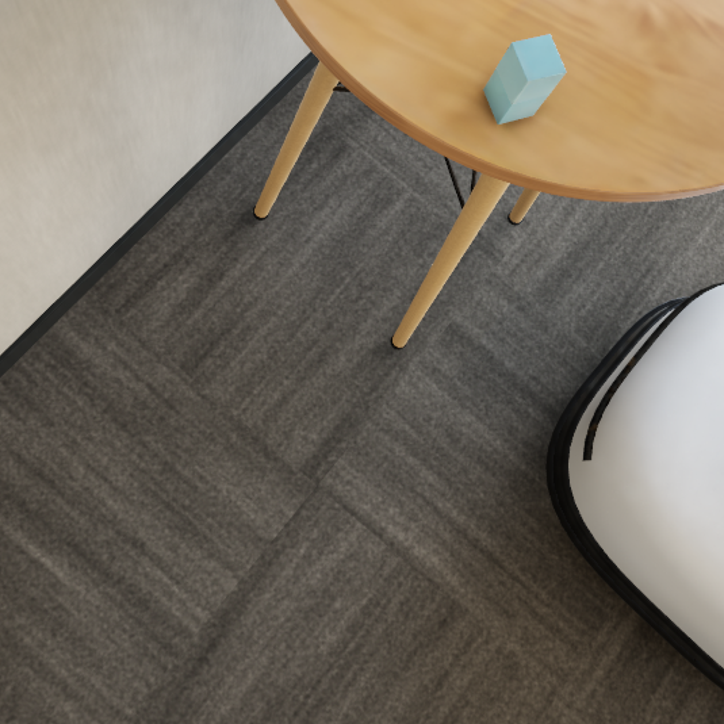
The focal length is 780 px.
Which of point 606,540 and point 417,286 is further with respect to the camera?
point 417,286

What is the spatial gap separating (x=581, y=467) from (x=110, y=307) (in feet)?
2.55

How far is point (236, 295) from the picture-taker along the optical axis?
4.260 feet

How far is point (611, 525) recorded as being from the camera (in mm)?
1131

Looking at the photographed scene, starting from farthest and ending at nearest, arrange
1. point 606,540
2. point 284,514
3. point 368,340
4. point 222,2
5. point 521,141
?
point 368,340 → point 284,514 → point 606,540 → point 222,2 → point 521,141

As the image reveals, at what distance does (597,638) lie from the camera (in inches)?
50.77

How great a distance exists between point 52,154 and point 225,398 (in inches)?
19.79

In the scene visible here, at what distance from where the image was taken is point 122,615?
1.17 meters

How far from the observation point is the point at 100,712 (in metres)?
1.14

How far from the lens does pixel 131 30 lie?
0.83 meters

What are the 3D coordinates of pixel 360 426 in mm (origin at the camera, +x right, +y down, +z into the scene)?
(-3, 106, 1291)

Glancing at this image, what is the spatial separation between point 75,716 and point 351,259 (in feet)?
2.70

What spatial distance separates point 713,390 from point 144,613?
0.89m

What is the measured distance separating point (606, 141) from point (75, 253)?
819 mm

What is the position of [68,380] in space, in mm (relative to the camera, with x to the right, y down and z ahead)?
(-465, 30, 1222)

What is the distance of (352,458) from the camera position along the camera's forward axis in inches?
50.31

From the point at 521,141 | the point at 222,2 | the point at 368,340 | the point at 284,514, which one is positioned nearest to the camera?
the point at 521,141

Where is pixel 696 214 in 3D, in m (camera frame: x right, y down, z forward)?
(0.632, -0.280, 1.489)

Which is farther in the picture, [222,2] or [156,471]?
[156,471]

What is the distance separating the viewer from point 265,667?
1.19 metres

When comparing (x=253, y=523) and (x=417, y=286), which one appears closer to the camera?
(x=253, y=523)

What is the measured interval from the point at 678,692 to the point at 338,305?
0.83 m

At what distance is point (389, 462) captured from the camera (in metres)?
1.29
